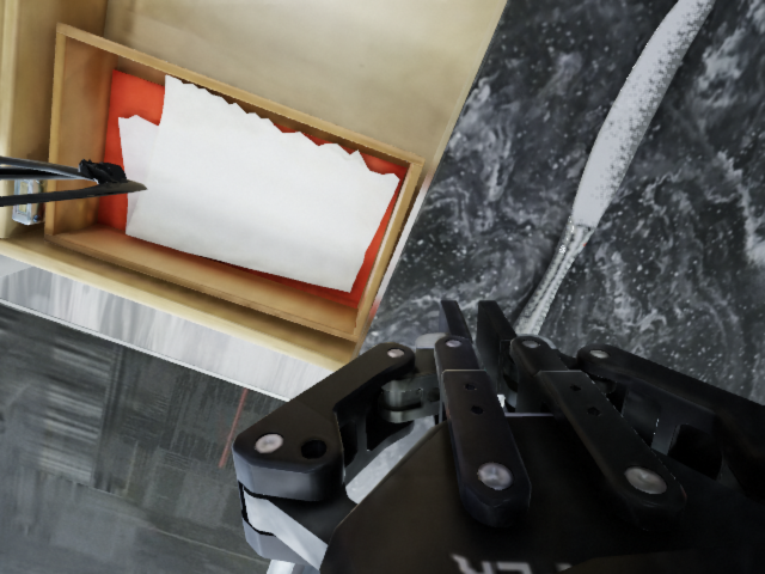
For the fingers to line up with the silver knife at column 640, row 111, the hand should shift 8.1 centimetres right.
Measured sideways from the fingers, the position of the white paper at column 234, row 191 is 16.7 centimetres left.
The lateral move that lines the hand up with the wooden tray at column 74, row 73 is 25.5 centimetres left.
